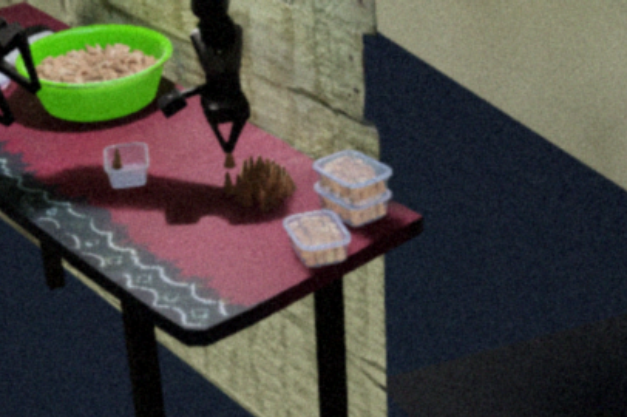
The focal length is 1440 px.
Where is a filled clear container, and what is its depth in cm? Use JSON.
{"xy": [363, 192], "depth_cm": 226.4}
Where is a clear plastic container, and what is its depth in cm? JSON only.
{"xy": [128, 156], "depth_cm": 254.6}
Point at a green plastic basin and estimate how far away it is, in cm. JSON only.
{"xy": [115, 99], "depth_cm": 268.3}
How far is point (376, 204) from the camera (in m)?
2.283
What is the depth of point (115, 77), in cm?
273.9
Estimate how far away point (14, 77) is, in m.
1.839
